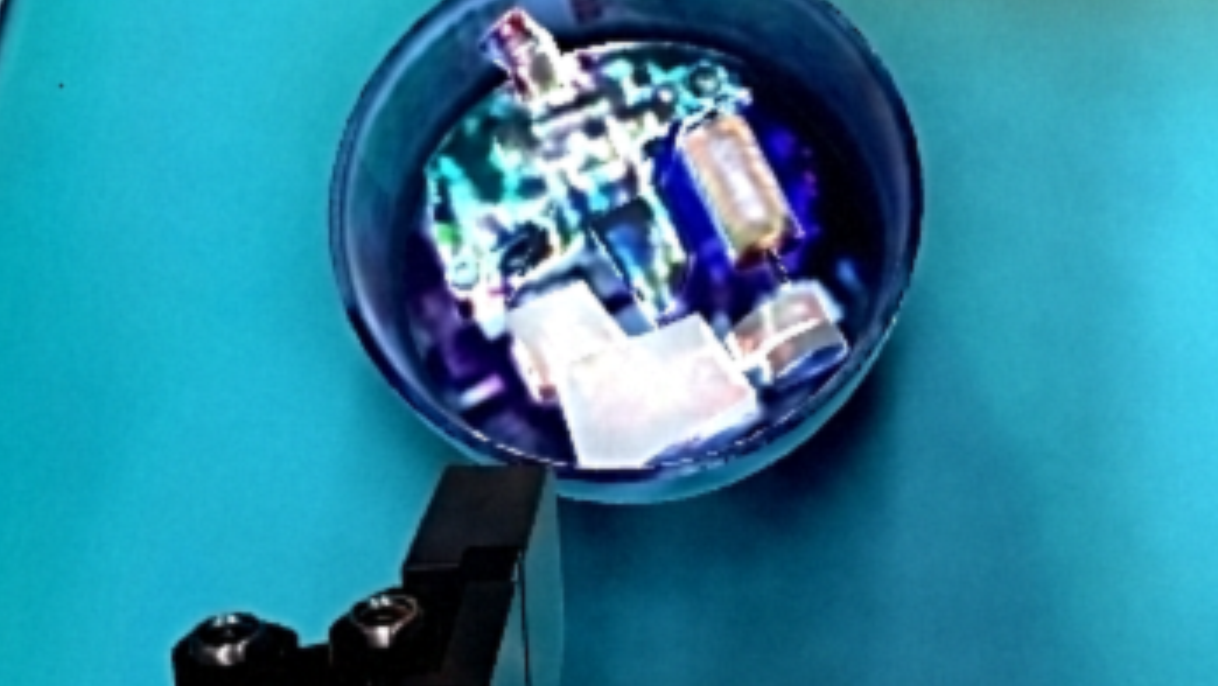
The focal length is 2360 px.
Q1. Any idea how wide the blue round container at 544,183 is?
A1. 62 mm.

